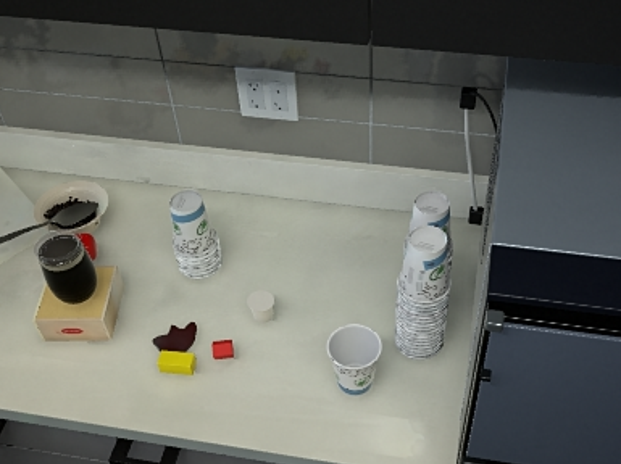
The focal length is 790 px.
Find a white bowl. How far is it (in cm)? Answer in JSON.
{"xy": [68, 198], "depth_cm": 167.4}
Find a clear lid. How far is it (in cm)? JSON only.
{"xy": [49, 247], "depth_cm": 137.5}
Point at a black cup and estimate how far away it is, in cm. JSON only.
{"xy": [76, 273], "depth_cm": 137.6}
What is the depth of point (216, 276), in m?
1.556
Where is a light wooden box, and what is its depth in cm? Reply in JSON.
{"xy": [83, 318], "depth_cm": 141.8}
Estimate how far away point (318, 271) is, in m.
1.556
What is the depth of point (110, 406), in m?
1.368
